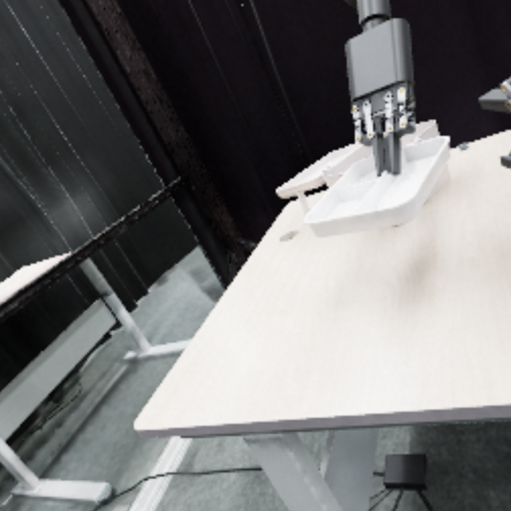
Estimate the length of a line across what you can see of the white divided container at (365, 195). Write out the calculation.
True span ~ 17.8 cm
Opposite edges: (308, 213), (439, 174)
Span in pixels = sqrt((439 - 308)**2 + (213 - 174)**2) = 137 px
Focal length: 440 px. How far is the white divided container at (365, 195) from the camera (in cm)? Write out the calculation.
Depth = focal length * true span / span in pixels = 440 * 17.8 / 137 = 57.2 cm
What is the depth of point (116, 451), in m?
1.668
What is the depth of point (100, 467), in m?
1.624
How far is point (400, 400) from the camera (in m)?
0.456
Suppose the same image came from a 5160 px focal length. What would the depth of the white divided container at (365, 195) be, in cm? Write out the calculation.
Depth = focal length * true span / span in pixels = 5160 * 17.8 / 137 = 670.4 cm
